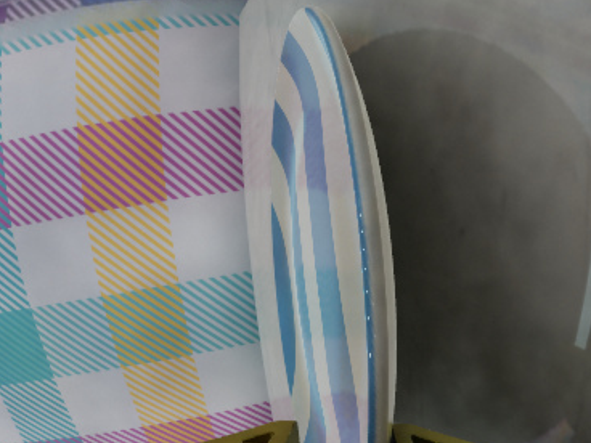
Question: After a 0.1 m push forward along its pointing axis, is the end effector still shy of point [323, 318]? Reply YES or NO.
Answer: NO

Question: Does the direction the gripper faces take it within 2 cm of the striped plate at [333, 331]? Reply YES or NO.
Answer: YES

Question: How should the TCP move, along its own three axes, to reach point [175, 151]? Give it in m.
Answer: 0.174 m left / 0.051 m up / 0.293 m forward

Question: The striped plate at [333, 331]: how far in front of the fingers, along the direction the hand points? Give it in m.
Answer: 0.039 m

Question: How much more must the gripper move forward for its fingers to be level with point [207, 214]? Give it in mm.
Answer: 300 mm

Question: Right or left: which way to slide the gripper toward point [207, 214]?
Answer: left

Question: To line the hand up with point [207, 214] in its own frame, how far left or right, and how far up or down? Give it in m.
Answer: 0.148 m left / 0.017 m down

